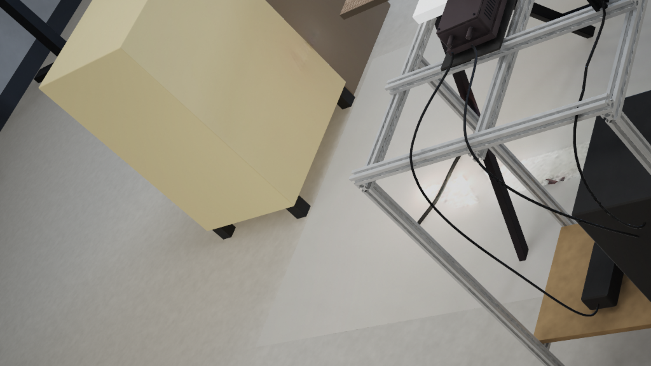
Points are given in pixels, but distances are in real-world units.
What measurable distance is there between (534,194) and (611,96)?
2.234 feet

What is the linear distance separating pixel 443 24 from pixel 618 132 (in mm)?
412

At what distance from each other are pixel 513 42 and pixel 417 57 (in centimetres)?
29.0

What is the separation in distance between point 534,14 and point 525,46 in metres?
1.034

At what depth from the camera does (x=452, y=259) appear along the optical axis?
2.124 metres

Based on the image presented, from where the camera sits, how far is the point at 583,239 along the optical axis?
2358 mm

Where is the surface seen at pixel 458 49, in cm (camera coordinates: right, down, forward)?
(22.3, -22.3, 199.8)

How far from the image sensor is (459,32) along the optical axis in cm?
197.0

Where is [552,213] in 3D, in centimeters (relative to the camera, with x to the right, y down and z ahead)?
(45.6, 6.2, 240.5)

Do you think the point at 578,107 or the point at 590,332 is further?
the point at 590,332

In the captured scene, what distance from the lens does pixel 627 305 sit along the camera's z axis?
7.105ft

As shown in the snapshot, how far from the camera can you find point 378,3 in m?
2.366

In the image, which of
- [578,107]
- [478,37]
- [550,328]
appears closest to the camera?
[578,107]

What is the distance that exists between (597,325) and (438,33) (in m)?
0.626

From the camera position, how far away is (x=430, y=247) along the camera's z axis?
82.27 inches

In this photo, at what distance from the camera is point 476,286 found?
216.6cm

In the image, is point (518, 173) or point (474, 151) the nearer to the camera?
point (474, 151)

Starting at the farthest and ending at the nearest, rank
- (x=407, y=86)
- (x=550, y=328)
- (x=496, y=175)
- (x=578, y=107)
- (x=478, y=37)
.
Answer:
1. (x=496, y=175)
2. (x=550, y=328)
3. (x=407, y=86)
4. (x=478, y=37)
5. (x=578, y=107)

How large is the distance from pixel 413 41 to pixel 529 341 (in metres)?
0.599

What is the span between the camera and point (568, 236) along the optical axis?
2.394 meters

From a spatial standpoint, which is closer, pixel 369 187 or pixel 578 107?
pixel 578 107

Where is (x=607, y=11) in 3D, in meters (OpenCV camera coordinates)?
(0.428, -0.260, 1.815)

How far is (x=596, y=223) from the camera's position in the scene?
1.935 metres
